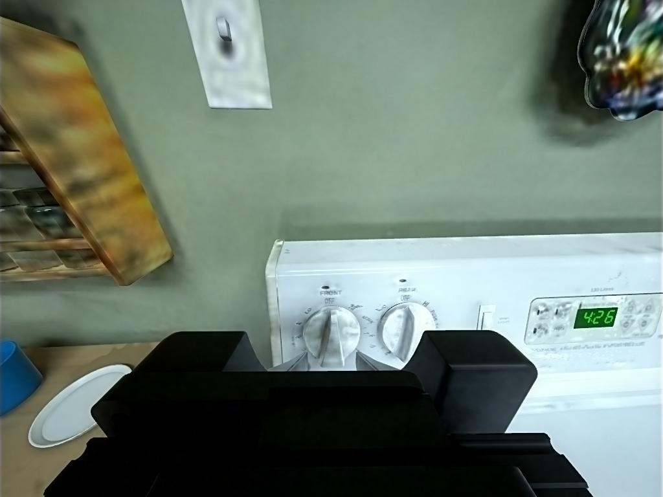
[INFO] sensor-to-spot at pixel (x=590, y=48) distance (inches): 7.4
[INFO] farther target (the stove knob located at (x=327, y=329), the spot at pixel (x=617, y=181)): spot at pixel (x=617, y=181)
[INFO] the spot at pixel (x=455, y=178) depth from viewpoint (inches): 10.7
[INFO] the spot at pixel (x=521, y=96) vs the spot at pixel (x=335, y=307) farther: spot at pixel (x=521, y=96)
